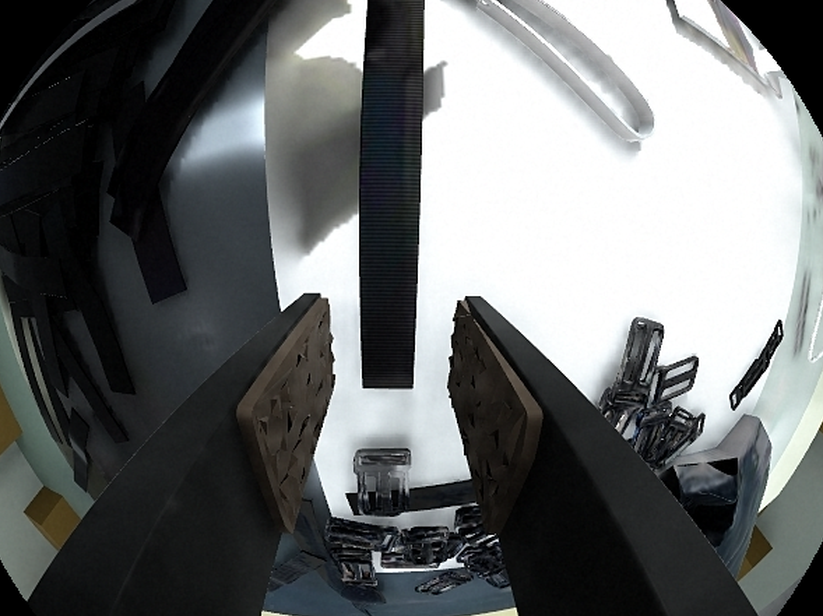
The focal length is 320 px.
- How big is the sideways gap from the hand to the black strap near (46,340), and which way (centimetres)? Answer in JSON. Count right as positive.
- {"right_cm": -17.4}
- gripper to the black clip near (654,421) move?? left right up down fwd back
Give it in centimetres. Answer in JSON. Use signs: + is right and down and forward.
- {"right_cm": 12.1, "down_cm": 4.9, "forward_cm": 1.6}
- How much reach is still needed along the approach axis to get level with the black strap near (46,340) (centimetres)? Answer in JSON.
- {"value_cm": 1.2}
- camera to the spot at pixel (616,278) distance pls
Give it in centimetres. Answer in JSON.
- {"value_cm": 9.5}
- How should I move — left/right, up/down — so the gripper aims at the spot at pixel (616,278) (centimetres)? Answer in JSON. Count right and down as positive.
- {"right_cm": 7.9, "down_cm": -1.5}
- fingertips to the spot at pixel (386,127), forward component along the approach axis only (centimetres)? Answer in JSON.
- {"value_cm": 2.0}
